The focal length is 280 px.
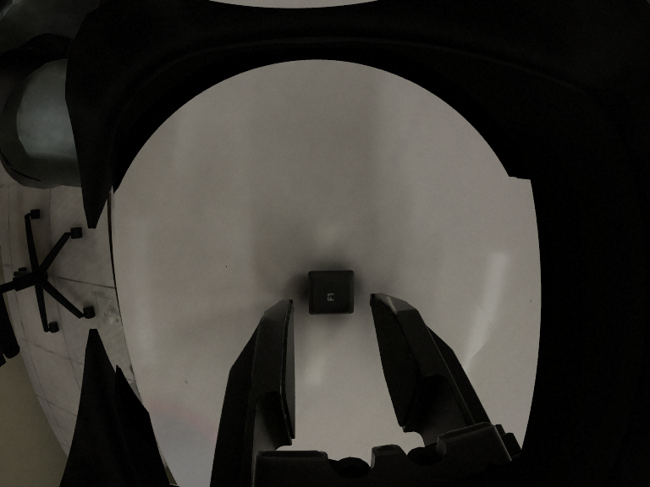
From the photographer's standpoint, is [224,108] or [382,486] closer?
[382,486]

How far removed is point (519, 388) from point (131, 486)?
0.20 m

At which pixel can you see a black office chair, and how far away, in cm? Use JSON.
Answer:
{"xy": [19, 283], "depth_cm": 56.8}

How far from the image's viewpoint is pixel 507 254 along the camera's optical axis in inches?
4.81

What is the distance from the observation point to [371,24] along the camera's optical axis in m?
0.01

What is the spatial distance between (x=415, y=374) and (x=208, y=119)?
0.12 m

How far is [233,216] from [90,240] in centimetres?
105.2

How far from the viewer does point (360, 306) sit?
121mm

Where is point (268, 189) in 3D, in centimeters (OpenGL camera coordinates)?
(-2.3, 2.2, -11.2)

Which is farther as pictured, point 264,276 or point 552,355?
point 264,276

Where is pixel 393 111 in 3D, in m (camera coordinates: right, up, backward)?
(0.029, 0.057, -0.111)

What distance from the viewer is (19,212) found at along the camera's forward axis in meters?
0.74

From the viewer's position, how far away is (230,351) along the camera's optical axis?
0.392 feet

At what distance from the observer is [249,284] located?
4.58 inches

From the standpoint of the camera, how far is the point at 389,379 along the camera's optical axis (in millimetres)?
83

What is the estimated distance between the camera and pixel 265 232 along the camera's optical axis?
4.49 inches

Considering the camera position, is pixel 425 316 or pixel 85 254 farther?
pixel 85 254

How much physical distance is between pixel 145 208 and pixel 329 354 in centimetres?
10.7
